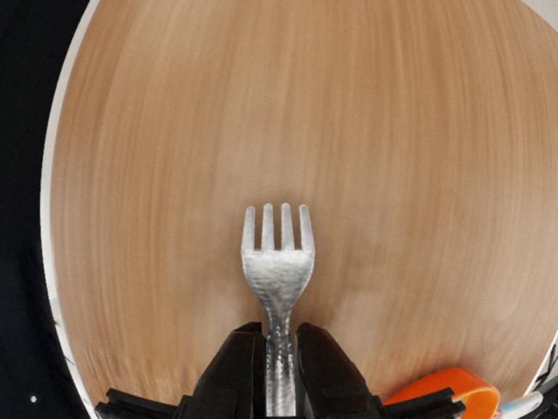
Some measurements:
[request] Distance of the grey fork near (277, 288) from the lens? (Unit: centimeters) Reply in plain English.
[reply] The depth of the grey fork near (277, 288) is 7.2 cm.
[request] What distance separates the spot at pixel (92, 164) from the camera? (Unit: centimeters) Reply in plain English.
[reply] From the look of it, the spot at pixel (92, 164) is 9.7 cm from the camera.
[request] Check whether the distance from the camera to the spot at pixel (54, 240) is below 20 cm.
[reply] yes
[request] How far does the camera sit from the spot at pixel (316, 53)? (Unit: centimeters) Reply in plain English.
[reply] The camera sees the spot at pixel (316, 53) at a depth of 9.0 cm.
